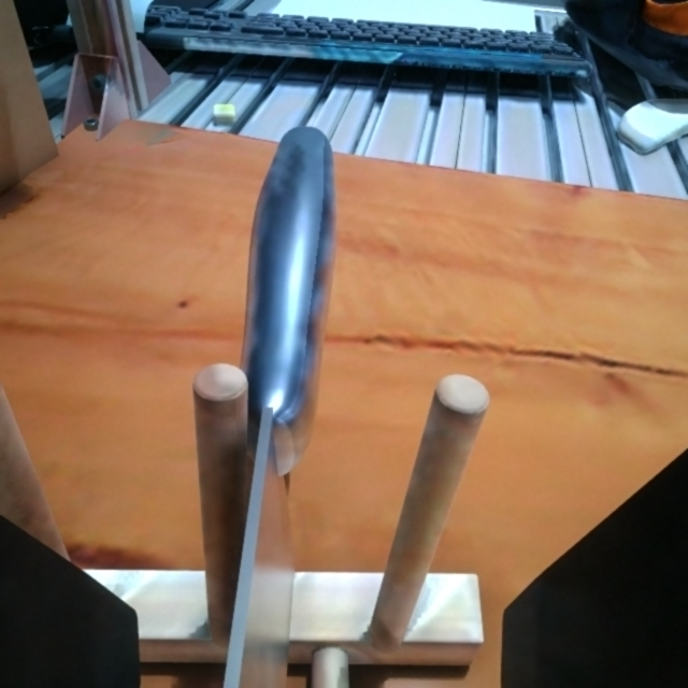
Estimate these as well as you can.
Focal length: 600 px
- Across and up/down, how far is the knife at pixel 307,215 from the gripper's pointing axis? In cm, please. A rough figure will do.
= left 1 / up 6
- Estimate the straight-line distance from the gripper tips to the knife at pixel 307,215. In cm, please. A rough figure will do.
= 10
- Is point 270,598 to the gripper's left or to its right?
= left
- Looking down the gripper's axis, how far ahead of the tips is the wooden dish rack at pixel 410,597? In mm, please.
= 58
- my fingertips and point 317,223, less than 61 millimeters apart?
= no
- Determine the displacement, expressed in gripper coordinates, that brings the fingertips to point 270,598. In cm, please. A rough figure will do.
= left 1 / down 1 / forward 3
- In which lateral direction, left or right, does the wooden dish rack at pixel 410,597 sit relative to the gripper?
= right
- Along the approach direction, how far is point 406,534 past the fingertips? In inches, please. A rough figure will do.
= 2
